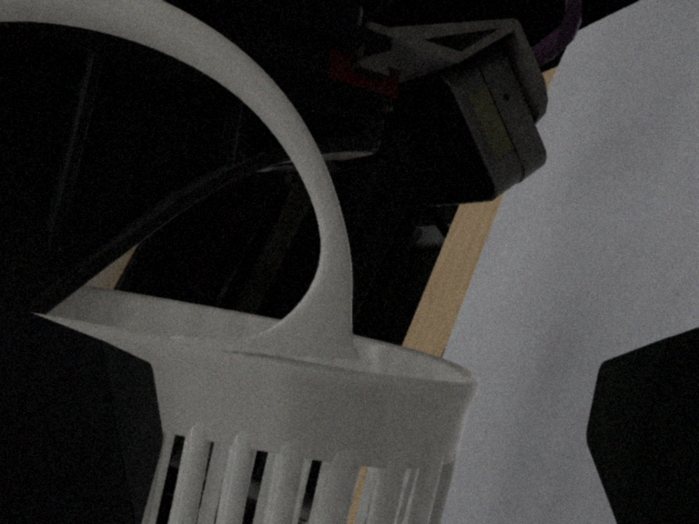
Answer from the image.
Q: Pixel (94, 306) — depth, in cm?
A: I'd estimate 19.6 centimeters.
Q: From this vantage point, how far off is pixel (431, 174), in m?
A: Maybe 0.246 meters.
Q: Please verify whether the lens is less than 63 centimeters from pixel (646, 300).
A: Yes.
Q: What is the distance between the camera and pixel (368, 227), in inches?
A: I'd say 51.2 inches.
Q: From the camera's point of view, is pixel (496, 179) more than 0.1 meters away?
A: Yes.
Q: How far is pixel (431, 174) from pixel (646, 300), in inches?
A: roughly 7.1 inches
